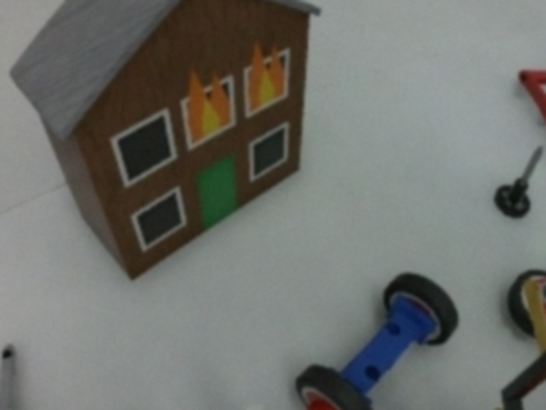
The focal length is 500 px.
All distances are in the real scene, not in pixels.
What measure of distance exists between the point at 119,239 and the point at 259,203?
11.4cm

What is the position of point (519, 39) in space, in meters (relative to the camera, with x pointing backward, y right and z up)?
(-0.539, 0.299, 0.208)

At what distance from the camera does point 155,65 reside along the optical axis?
0.224m

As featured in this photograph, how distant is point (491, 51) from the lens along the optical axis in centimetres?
51.2

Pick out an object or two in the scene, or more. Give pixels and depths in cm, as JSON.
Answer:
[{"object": "house", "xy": [179, 141], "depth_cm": 26.7}]

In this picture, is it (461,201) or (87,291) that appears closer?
(87,291)

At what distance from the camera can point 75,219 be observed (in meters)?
0.348

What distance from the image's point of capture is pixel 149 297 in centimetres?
30.7

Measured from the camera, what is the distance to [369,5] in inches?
22.18

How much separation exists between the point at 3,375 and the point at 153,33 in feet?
0.694

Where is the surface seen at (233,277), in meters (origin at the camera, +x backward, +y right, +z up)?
(-0.318, -0.026, -0.046)

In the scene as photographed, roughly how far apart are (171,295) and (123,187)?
8.6cm

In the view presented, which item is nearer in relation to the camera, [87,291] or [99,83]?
[99,83]

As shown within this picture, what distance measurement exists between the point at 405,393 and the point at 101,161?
211 millimetres

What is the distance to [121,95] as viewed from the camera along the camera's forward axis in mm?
220

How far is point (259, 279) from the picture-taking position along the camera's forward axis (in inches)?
12.49

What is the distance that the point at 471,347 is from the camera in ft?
0.940
